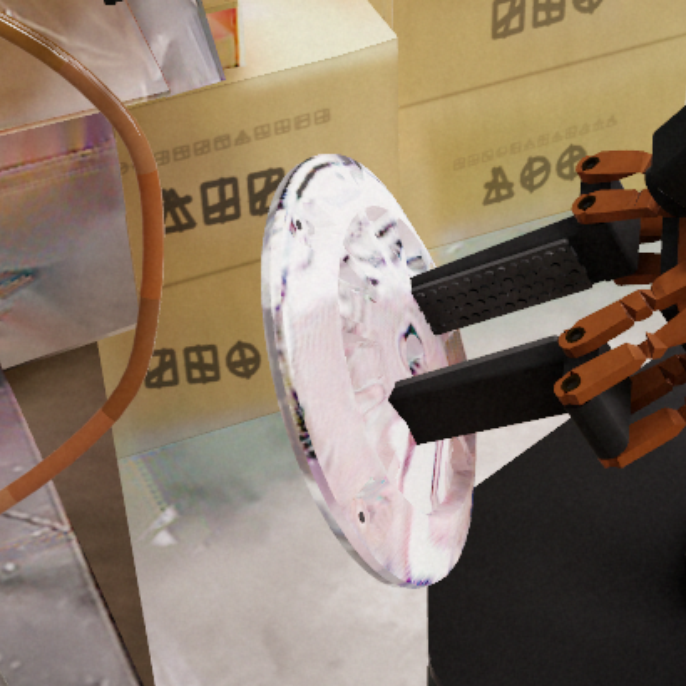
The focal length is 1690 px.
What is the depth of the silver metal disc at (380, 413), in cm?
52.0
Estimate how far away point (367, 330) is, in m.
0.503
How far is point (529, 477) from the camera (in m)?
1.268
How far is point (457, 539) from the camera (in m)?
0.546
